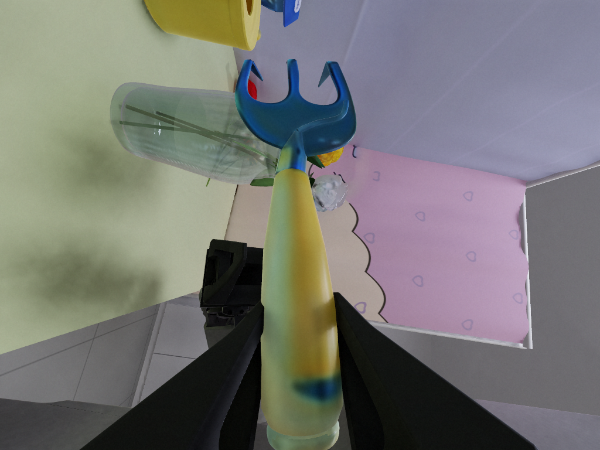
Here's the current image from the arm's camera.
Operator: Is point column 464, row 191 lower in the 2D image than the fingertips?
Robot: no
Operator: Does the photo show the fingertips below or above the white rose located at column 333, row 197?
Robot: below
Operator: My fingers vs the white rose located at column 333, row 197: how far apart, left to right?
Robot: right: 3.5 cm
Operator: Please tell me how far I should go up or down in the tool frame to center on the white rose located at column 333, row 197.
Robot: up: 1.7 cm
